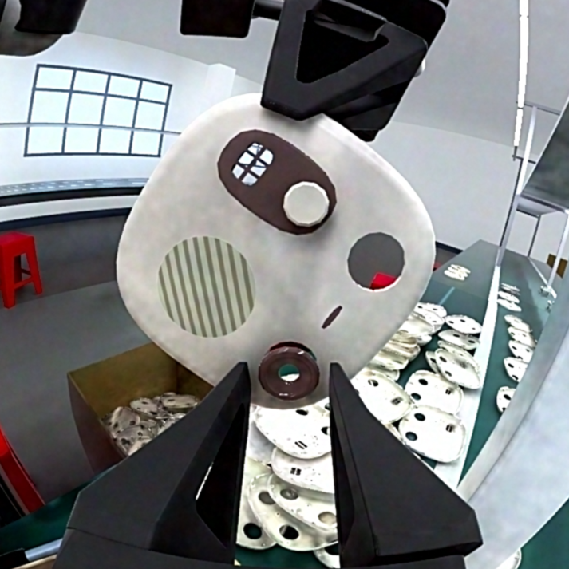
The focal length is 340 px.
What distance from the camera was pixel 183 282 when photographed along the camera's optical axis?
0.372 feet

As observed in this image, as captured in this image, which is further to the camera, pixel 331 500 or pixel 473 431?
pixel 473 431

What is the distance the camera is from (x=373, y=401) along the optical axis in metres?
0.477

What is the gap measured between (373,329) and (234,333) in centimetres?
4.9

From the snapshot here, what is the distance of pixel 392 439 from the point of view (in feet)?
0.218

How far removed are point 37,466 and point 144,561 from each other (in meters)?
1.432

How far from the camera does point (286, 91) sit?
9.6 cm

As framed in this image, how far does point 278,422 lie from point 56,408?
139.0 cm

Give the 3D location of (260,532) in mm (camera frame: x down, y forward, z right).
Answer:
(247, 274, -29)

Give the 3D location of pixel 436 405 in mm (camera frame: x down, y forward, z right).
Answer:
(206, 513, 261)

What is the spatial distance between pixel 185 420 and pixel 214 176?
0.242ft

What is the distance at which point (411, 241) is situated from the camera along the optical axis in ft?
0.347

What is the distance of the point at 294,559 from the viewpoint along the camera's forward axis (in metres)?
0.247

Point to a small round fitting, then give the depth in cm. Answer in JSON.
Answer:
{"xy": [271, 384], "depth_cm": 11.3}

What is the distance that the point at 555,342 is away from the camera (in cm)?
8.6

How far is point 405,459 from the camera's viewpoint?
0.059 m

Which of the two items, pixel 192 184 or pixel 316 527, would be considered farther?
pixel 316 527

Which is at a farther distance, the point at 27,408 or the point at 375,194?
the point at 27,408
